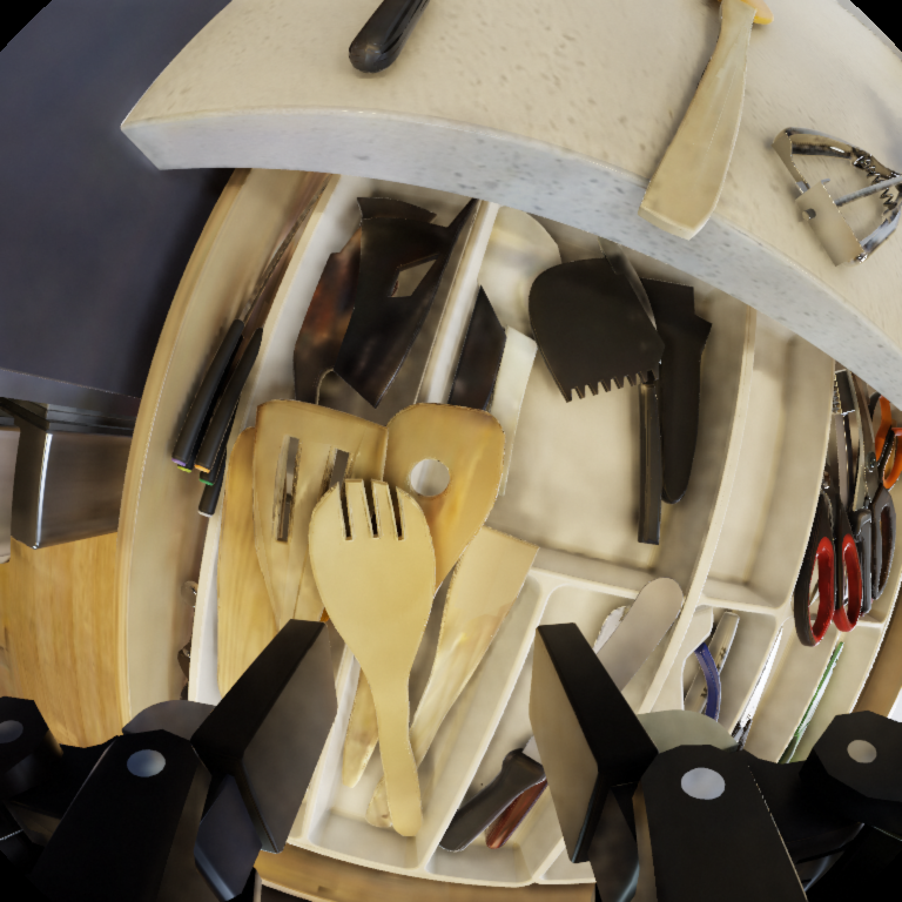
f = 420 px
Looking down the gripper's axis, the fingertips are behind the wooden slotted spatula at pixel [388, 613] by 125mm.
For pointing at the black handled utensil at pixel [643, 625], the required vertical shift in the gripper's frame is down.
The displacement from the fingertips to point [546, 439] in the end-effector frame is 63mm right, 40mm up and 186mm forward.
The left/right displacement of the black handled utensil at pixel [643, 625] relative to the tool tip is 112mm right.
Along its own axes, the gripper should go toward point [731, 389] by 181mm right and 74mm up.
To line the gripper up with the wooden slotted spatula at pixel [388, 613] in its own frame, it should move 28mm left and 46mm down.
